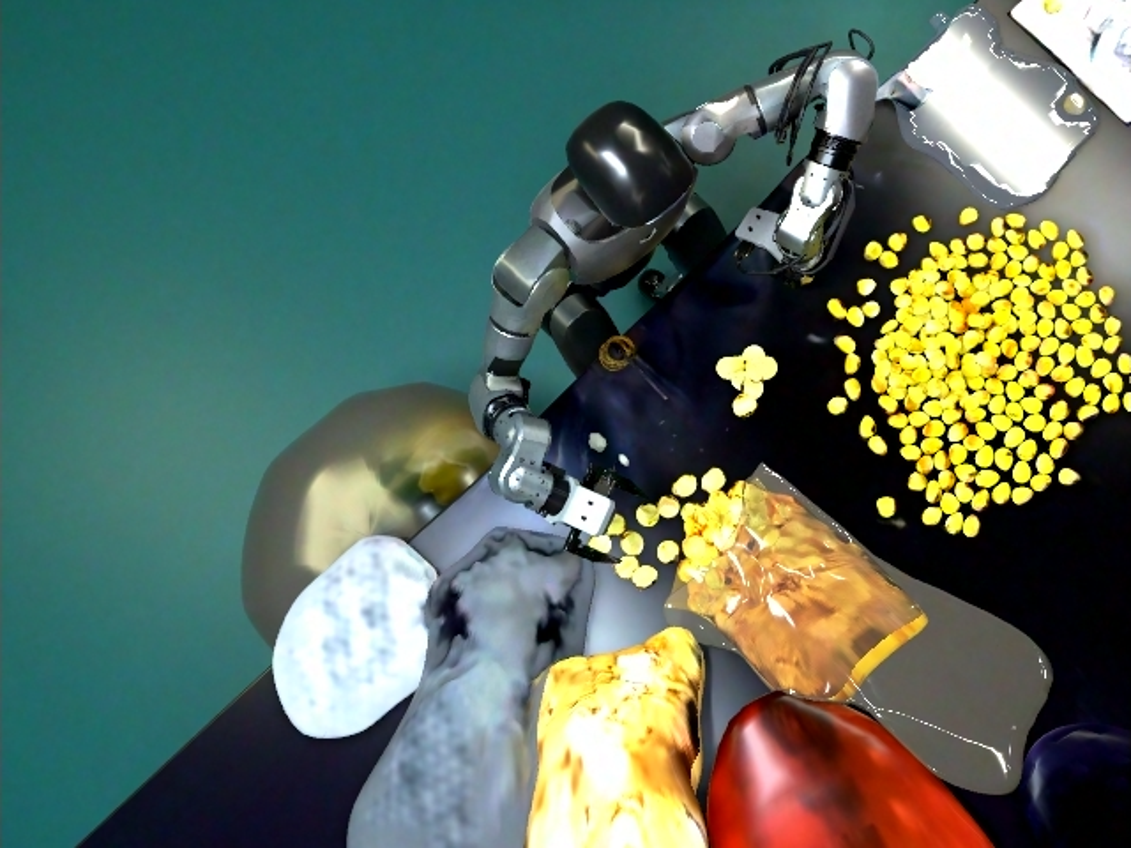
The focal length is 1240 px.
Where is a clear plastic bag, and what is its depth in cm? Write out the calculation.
Location: (986, 99)
Edges: (917, 51), (1065, 167)
Apparent span = sqrt((1065 - 917)^2 + (167 - 51)^2) = 188 px
Physical span: about 27.2 cm
Distance = focal length * physical span / apparent span = 1240 * 27.2 / 188 = 179.4 cm
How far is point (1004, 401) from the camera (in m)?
1.711
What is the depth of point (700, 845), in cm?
161.8
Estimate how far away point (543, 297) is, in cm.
154.0
